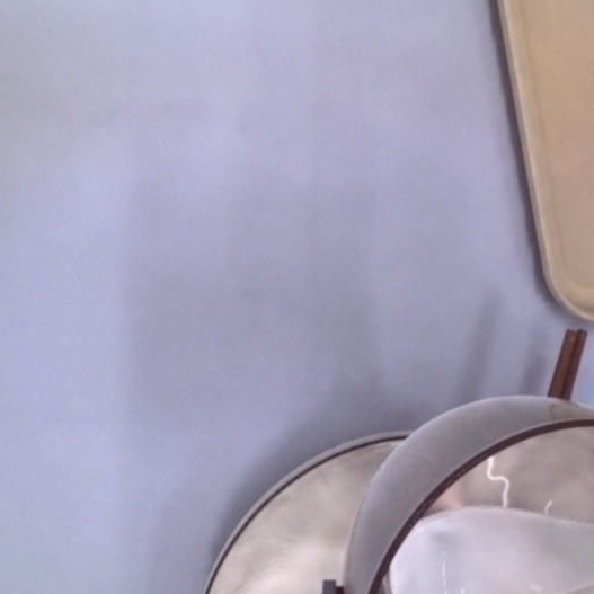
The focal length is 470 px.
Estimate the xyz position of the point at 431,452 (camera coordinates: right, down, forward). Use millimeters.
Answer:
(36, 40, 126)

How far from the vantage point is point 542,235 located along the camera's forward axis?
0.753 ft

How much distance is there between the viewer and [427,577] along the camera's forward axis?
173mm

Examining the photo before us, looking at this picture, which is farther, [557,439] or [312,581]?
[312,581]

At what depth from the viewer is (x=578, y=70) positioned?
0.762ft

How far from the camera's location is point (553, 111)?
0.766 feet

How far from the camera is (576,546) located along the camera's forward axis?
0.15 m

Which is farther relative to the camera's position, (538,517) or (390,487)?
(538,517)

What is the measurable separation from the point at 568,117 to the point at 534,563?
208 mm

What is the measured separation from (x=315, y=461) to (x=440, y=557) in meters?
0.06

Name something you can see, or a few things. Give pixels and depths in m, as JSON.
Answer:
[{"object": "white soup spoon", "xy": [501, 576], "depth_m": 0.167}, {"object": "brown wooden chopstick", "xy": [569, 375], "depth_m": 0.216}]

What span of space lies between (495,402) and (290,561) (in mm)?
155

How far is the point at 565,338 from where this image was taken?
215mm

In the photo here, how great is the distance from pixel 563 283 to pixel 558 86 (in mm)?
104

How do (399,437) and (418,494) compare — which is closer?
(418,494)

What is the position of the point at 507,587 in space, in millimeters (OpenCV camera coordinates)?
(72, 98, 165)

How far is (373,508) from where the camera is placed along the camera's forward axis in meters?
0.13

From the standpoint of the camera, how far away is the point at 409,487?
0.12 m
